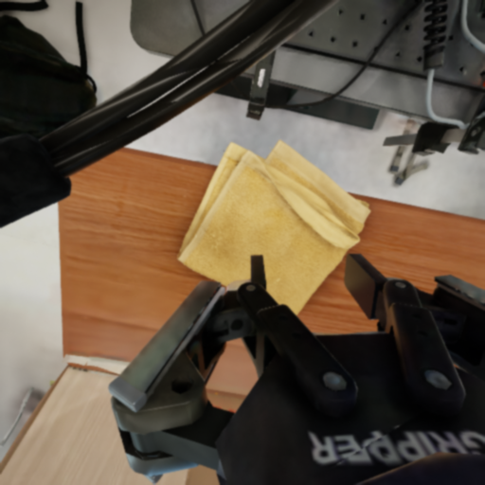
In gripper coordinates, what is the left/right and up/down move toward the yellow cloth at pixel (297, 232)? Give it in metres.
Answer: 0.026 metres to the right; 0.029 metres down
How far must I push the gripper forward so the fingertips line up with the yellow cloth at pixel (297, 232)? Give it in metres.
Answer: 0.152 metres
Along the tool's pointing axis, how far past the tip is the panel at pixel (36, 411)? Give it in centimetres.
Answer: 10.8 centimetres
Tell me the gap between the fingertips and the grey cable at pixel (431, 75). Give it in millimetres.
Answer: 270 millimetres
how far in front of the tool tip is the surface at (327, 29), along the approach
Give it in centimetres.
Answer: 21.1 centimetres
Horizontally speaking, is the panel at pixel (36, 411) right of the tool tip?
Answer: no
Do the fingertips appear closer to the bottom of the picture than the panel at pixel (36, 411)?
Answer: no
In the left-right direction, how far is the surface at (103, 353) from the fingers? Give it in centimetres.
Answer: 25.3 centimetres to the left
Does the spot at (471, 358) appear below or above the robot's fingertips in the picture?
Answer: below
